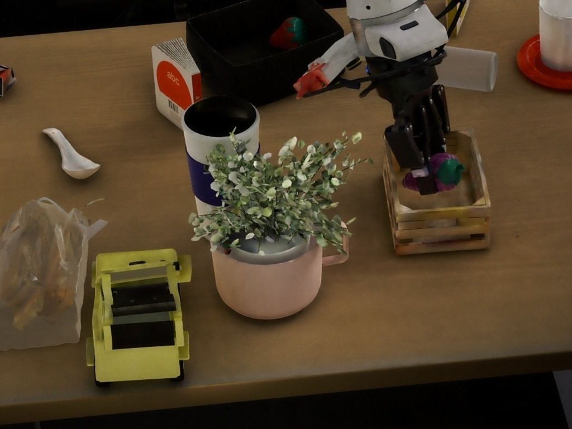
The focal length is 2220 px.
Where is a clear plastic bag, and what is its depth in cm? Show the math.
Pixel: (42, 251)
Edge pixels: (24, 349), (60, 206)
Apparent span = sqrt((60 - 24)^2 + (349 - 206)^2) = 147 px
Physical span: about 17.1 cm
Distance = focal length * physical span / apparent span = 2220 * 17.1 / 147 = 258.2 cm
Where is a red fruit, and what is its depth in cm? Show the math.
Pixel: (295, 32)
Edge pixels: (269, 41), (307, 27)
Apparent span = sqrt((307 - 269)^2 + (41 - 27)^2) = 40 px
Physical span: about 5.3 cm
Distance = focal length * physical span / apparent span = 2220 * 5.3 / 40 = 294.1 cm
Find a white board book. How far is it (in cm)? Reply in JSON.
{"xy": [179, 95], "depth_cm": 275.6}
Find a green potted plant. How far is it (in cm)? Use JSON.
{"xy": [255, 241], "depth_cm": 246.0}
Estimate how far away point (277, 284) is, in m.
2.443
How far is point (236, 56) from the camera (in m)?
2.904
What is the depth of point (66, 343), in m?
2.469
